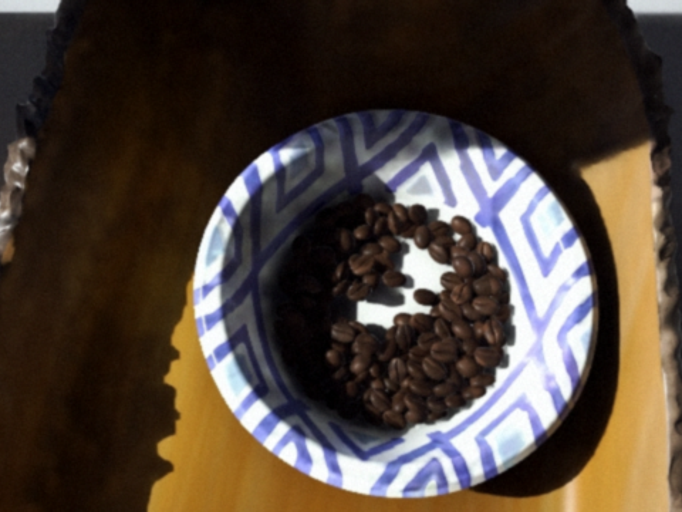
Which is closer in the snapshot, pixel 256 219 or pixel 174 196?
pixel 256 219

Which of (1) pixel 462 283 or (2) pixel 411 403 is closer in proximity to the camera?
(2) pixel 411 403

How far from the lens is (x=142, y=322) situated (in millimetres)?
349

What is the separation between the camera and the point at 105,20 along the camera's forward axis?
0.345 m

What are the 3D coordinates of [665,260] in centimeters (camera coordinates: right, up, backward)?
(12.3, -0.2, -32.7)

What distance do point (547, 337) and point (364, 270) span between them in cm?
7.7

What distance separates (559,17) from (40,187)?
0.712ft

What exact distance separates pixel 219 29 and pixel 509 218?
0.501 ft

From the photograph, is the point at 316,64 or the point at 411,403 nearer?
the point at 411,403

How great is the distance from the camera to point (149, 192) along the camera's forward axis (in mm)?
361

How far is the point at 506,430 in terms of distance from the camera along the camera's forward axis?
0.310 meters

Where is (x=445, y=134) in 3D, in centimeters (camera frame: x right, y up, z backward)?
(4.2, 4.9, -34.4)

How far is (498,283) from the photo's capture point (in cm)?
35.3

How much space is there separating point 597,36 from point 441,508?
0.651ft

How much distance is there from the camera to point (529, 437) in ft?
1.009

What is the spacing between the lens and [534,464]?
0.338 metres

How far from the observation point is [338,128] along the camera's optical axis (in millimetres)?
342
